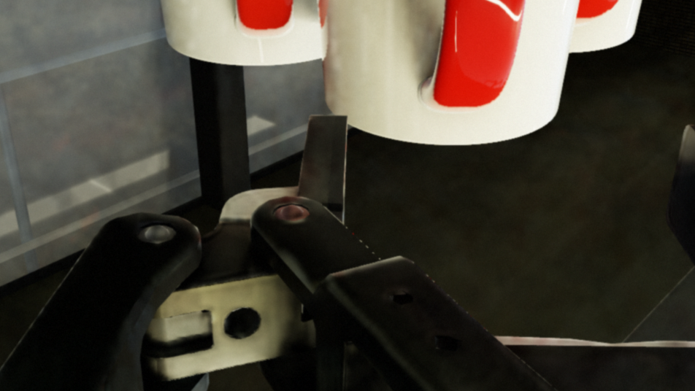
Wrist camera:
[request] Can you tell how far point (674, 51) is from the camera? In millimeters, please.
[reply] 891
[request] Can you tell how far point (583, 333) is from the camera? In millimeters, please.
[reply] 463
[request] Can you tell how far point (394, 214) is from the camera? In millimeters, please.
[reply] 582
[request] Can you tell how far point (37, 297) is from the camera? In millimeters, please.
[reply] 494
